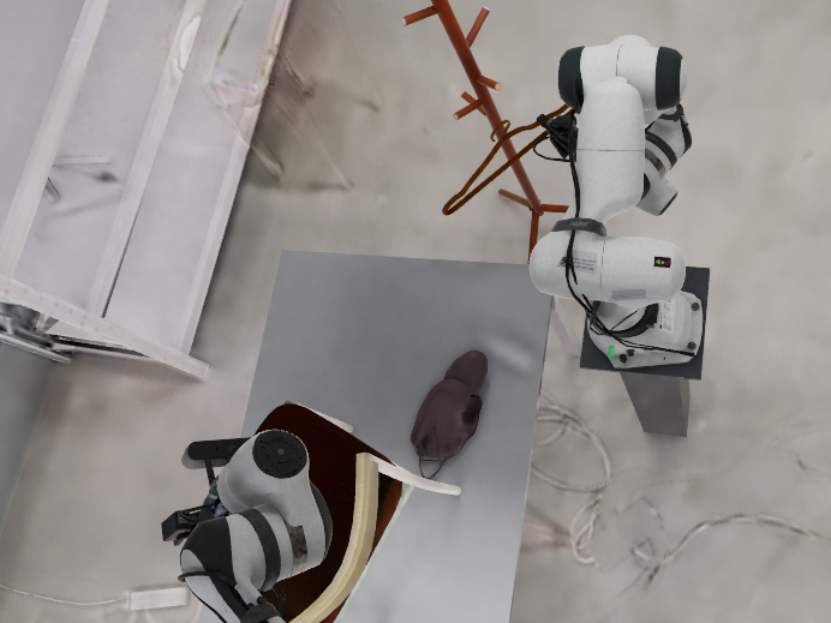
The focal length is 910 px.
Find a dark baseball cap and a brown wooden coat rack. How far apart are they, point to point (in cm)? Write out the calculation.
Dark baseball cap: at (450, 406), depth ≈ 219.3 cm
Brown wooden coat rack: at (482, 83), depth ≈ 211.4 cm
Offset across the image ≈ 76.9 cm
Depth offset = 219.3 - 211.4 = 7.9 cm
Straight-line distance = sqrt(offset across the image^2 + depth offset^2) = sqrt(76.9^2 + 7.9^2) = 77.3 cm
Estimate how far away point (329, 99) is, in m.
3.485
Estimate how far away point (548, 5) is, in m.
3.400
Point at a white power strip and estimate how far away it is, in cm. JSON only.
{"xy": [183, 592], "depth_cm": 296.8}
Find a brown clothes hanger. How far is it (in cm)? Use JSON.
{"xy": [486, 162], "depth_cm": 205.3}
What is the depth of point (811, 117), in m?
3.036
